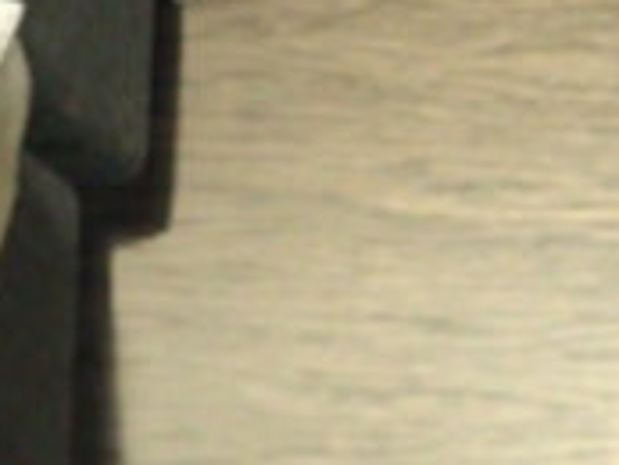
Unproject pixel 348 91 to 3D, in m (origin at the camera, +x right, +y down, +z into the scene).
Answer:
(0.018, -0.063, 0.902)

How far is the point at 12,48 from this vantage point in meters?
0.12

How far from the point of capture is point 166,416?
887 mm

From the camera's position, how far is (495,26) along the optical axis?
0.90 metres

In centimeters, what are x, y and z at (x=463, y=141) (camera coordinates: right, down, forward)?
(6.8, -4.1, 89.2)

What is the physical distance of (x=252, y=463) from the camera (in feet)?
2.89

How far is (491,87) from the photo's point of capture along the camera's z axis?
2.934 ft

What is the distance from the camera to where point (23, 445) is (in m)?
0.71

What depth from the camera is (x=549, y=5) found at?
35.32 inches

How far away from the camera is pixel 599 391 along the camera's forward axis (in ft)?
2.84

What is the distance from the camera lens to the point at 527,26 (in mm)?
897
